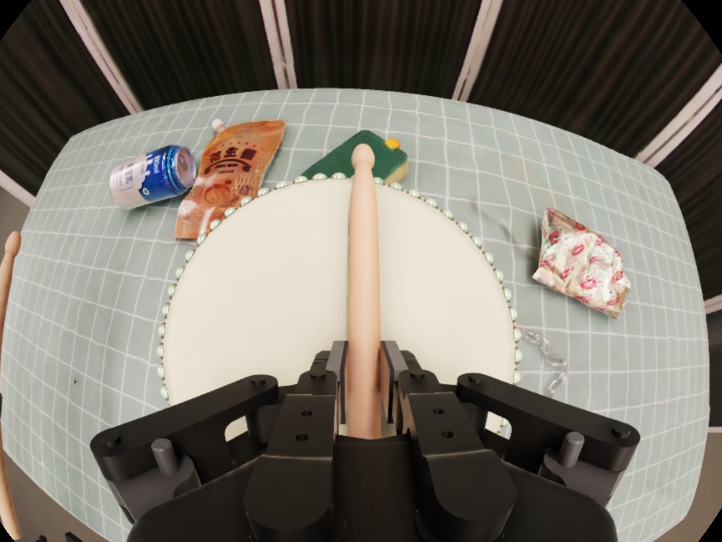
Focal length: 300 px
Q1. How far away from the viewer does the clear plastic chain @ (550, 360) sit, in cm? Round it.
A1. 26

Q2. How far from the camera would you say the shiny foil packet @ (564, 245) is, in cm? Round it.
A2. 27

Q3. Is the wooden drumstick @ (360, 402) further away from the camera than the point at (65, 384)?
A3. no

